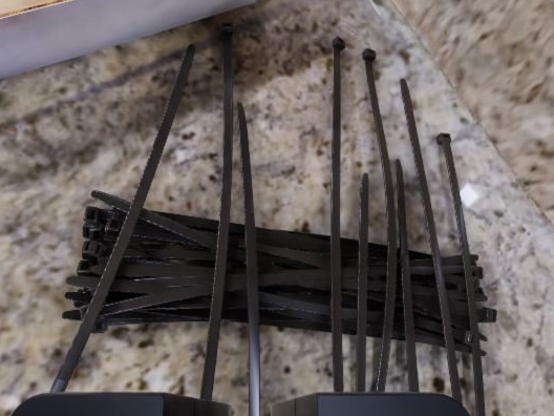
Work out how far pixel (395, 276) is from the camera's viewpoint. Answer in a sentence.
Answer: Looking through the camera, pixel (395, 276) is about 0.191 m away.
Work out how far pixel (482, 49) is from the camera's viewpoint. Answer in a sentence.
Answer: Looking through the camera, pixel (482, 49) is about 0.230 m away.
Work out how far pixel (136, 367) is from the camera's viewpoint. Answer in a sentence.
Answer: Looking through the camera, pixel (136, 367) is about 0.161 m away.
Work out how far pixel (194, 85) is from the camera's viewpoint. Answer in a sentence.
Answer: Looking through the camera, pixel (194, 85) is about 0.201 m away.
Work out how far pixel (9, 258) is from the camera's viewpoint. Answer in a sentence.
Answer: Looking through the camera, pixel (9, 258) is about 0.156 m away.
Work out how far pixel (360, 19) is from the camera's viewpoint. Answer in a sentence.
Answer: Looking through the camera, pixel (360, 19) is about 0.247 m away.
